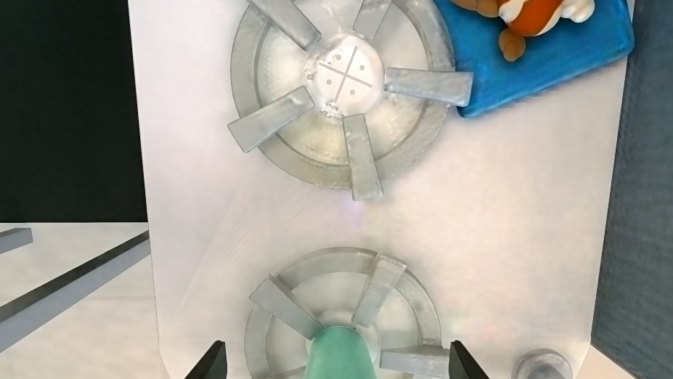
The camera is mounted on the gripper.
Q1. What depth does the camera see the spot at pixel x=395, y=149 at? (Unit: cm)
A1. about 23.2 centimeters

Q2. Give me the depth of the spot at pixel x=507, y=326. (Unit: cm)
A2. about 25.9 centimeters

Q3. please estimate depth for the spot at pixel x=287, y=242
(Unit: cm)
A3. about 24.8 centimeters

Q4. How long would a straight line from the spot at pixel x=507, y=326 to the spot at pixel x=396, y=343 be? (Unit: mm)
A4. about 79 millimeters

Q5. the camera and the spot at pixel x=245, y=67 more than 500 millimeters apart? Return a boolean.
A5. false

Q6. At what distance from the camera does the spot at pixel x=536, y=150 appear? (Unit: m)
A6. about 0.243 meters

